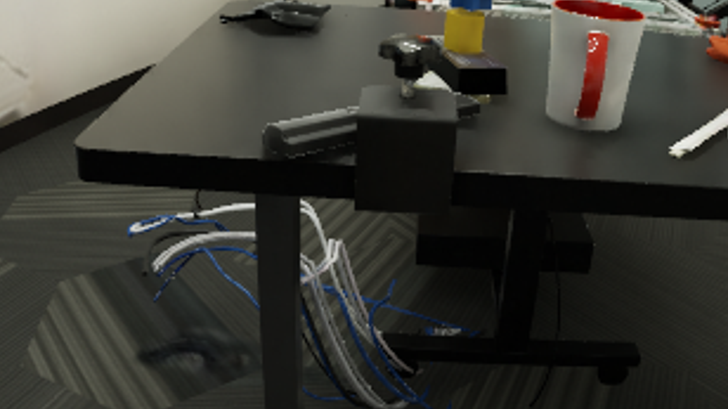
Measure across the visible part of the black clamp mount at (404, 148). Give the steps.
Real size ~ 13.9 cm
Edge pixels: (401, 212), (412, 36)
Apparent size = sqrt((412 - 401)**2 + (212 - 36)**2) = 176 px
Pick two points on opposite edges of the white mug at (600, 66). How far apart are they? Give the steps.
Real size ~ 7.7 cm
Edge pixels: (550, 62), (633, 69)
Apparent size = sqrt((633 - 550)**2 + (69 - 62)**2) = 83 px
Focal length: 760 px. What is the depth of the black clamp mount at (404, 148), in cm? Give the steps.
Distance from the camera = focal length * real size / apparent size = 760 * 13.9 / 176 = 60.0 cm
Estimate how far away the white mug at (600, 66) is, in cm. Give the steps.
Distance from the camera = focal length * real size / apparent size = 760 * 7.7 / 83 = 70.5 cm
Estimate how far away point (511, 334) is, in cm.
159.0
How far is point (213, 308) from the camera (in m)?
1.837
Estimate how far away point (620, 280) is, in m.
2.107
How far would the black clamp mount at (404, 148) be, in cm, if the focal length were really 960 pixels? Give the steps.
Distance from the camera = focal length * real size / apparent size = 960 * 13.9 / 176 = 75.8 cm
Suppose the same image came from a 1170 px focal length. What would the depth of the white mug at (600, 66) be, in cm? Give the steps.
Distance from the camera = focal length * real size / apparent size = 1170 * 7.7 / 83 = 108.5 cm
